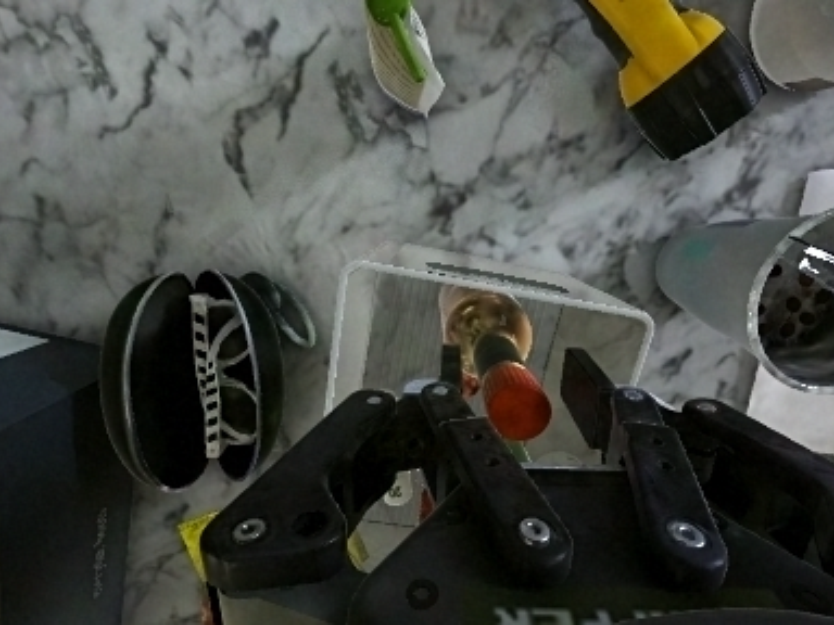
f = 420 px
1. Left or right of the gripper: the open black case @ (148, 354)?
Left, that's it.
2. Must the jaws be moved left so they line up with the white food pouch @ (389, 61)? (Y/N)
Y
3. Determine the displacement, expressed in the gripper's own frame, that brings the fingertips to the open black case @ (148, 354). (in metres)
Move 0.24 metres to the left, 0.05 metres down and 0.13 metres forward.
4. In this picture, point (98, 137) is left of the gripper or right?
left
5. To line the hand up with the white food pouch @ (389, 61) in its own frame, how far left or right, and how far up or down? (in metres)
To line the gripper up with the white food pouch @ (389, 61) in its own frame, it should move 0.05 metres to the left and 0.13 metres up.
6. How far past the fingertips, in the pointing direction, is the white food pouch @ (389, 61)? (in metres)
Around 0.10 metres to go.
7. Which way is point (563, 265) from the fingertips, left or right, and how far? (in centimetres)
7 centimetres to the right or so.
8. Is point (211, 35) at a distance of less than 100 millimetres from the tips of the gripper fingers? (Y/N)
N
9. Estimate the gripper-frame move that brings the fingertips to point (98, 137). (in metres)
Measured from the fingertips in the gripper frame, point (98, 137) lies 0.26 metres to the left, 0.10 metres up and 0.16 metres forward.
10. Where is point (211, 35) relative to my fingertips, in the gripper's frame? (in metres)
In the gripper's own frame, the offset from the fingertips to point (211, 35) is 0.18 metres to the left, 0.16 metres up and 0.16 metres forward.
